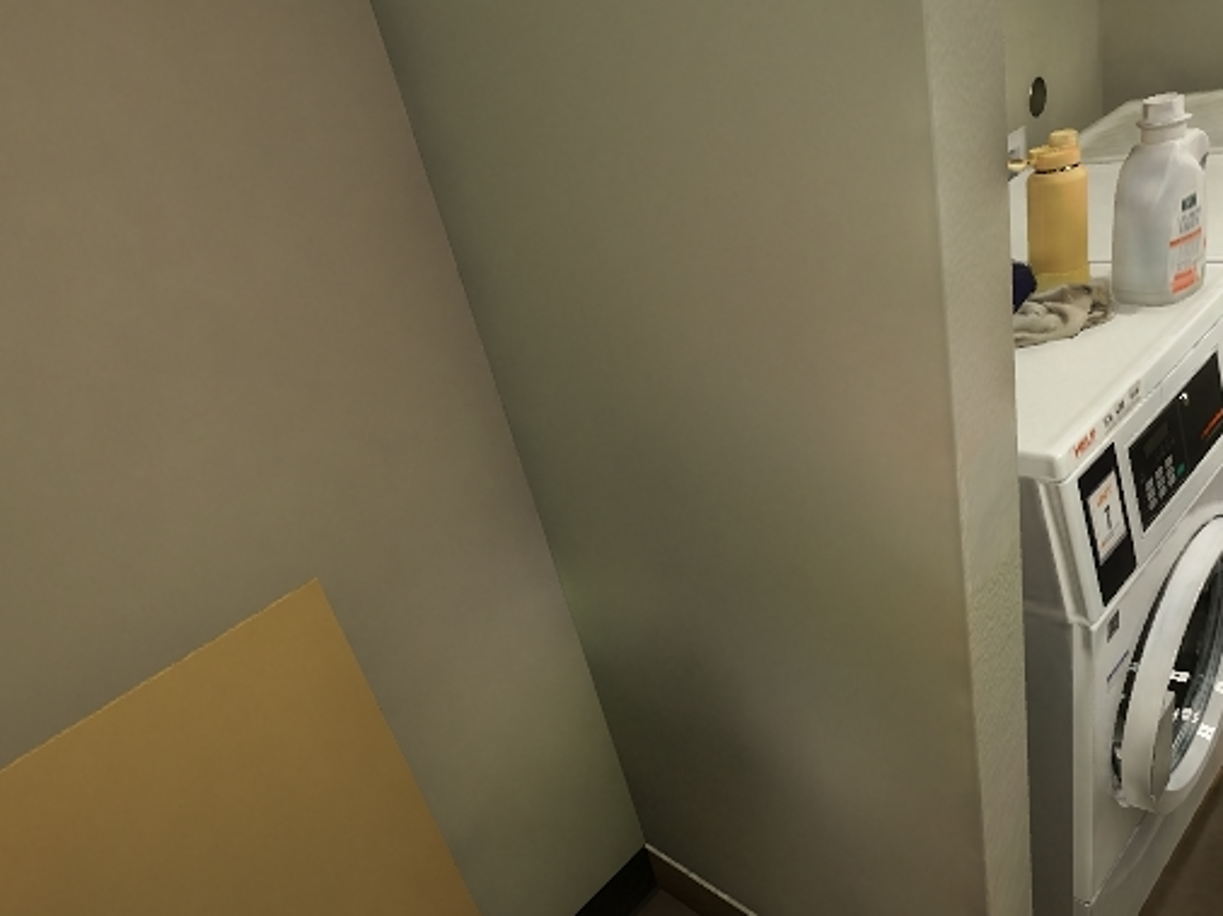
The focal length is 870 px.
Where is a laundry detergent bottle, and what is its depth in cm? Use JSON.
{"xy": [1175, 165], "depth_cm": 127.3}
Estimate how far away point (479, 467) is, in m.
1.46
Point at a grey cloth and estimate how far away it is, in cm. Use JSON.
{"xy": [1038, 312], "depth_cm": 136.9}
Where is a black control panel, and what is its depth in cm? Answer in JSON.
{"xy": [1200, 412], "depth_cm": 132.2}
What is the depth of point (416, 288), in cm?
132.2
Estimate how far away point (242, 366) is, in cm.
117.5
